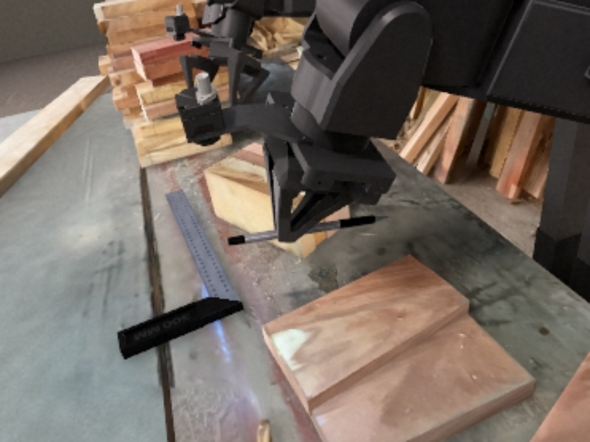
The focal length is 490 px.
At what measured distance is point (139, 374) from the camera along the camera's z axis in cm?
50.5

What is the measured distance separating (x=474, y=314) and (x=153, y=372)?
335 millimetres

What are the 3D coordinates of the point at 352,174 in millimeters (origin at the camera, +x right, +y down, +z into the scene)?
(35, -30, 298)

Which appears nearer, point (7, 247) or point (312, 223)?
point (312, 223)

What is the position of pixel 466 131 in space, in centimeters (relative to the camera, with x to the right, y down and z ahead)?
(72.8, -38.6, 204.3)

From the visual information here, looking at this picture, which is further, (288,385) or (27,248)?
(27,248)

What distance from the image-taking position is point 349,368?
425mm

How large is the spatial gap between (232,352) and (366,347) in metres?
0.149

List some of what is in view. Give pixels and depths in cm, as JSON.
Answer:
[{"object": "pinkish brown block", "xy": [430, 399], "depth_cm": 40.9}]

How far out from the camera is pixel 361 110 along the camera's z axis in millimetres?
284

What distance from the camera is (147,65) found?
0.851m

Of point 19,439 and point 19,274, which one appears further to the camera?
point 19,274

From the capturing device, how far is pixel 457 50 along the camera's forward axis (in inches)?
11.25

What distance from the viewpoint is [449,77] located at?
29.8 centimetres

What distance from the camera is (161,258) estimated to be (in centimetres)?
66.2

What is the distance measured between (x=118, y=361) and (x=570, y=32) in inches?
19.59

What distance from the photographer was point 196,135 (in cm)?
29.3
